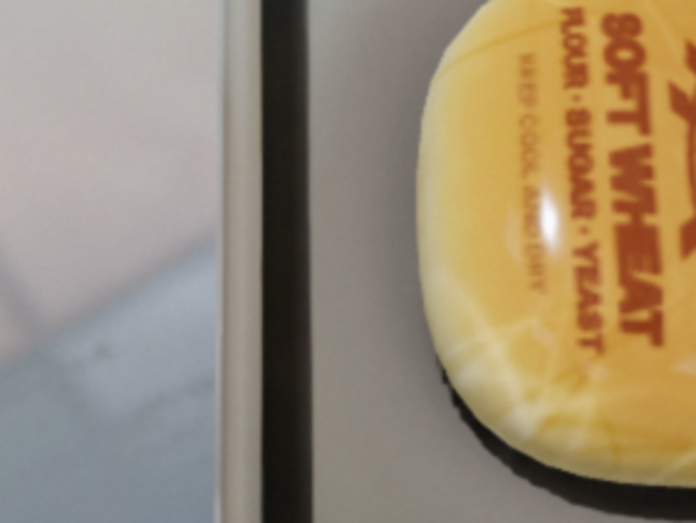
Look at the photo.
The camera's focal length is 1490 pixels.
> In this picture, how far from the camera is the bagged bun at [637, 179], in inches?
9.8 in
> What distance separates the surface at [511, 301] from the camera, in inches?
9.7 in
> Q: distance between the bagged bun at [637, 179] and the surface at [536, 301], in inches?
1.0 in
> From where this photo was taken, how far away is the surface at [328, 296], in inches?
10.6 in
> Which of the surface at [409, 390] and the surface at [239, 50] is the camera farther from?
The surface at [409, 390]
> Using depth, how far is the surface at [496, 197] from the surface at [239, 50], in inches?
2.2 in
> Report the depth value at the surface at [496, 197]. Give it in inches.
9.8 in
